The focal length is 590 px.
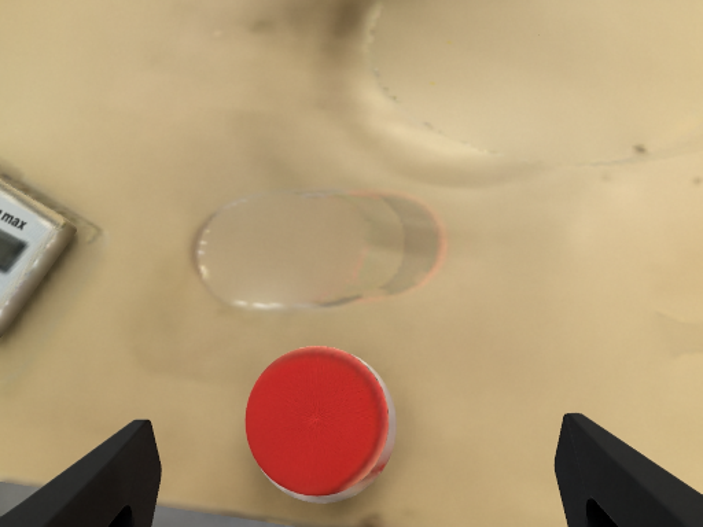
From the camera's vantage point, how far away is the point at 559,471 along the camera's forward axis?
0.110 meters

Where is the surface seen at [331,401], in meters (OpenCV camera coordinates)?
(-0.005, 0.037, 0.157)

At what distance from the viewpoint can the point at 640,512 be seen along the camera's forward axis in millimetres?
81

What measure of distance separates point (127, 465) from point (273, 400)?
6.4 centimetres

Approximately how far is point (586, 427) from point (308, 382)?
79 millimetres

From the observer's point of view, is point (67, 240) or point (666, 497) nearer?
point (666, 497)

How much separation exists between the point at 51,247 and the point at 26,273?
1.3 centimetres

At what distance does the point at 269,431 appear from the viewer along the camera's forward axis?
155 mm

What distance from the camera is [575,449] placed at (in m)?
0.102

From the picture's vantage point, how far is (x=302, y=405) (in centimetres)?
15.7

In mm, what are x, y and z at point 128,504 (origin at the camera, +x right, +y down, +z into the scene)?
(-37, 40, 97)

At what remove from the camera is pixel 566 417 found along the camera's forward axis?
0.350ft

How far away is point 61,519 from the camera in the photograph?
76 millimetres

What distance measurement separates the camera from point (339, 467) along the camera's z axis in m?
0.152

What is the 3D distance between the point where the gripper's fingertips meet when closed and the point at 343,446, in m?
0.046

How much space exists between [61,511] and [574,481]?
8.2 cm

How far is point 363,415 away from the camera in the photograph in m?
0.156

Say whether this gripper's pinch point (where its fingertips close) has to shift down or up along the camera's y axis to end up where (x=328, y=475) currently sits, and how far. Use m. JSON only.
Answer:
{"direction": "down", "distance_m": 0.021}

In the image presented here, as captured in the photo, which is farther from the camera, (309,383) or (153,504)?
(309,383)

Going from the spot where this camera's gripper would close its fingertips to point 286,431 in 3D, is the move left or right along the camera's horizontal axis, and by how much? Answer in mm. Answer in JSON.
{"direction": "left", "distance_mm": 18}

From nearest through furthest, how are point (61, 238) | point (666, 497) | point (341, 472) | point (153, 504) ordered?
point (666, 497)
point (153, 504)
point (341, 472)
point (61, 238)

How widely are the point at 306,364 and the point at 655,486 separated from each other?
97 mm

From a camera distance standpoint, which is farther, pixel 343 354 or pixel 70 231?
pixel 70 231

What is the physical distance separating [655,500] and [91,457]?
8.1 cm

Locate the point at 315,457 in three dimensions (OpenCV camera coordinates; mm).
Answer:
(-9, 51, 153)

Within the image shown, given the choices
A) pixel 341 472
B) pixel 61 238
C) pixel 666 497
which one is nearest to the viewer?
pixel 666 497

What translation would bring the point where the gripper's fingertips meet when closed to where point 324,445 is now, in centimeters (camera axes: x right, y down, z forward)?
(-0.8, 1.4, 4.3)
